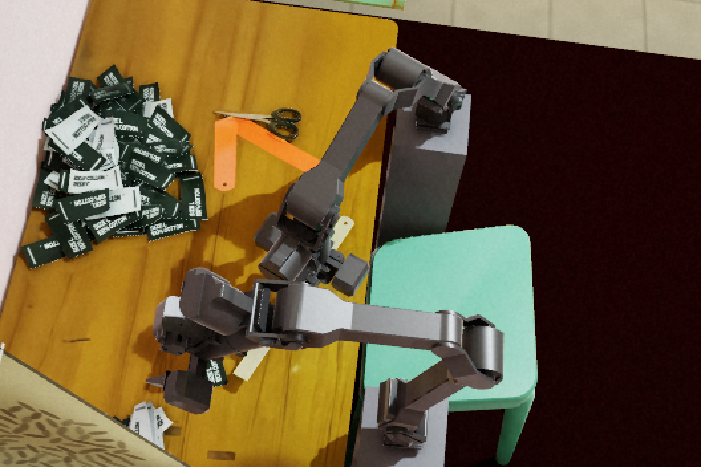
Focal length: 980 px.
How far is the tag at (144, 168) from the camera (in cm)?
168.0
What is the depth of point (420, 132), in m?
1.867
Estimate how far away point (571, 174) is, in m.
2.760
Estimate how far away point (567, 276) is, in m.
2.619
